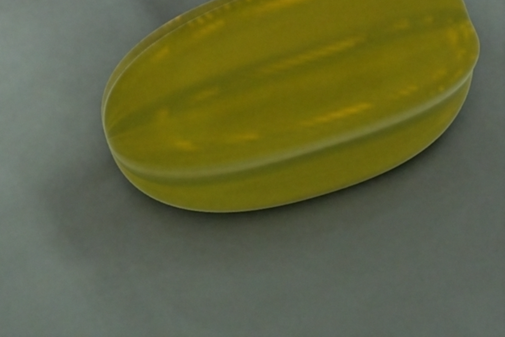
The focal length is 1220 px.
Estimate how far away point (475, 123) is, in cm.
35.4
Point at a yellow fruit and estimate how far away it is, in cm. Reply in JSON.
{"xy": [305, 92], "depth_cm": 31.0}
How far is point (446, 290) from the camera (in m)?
0.310
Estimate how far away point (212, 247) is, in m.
0.328
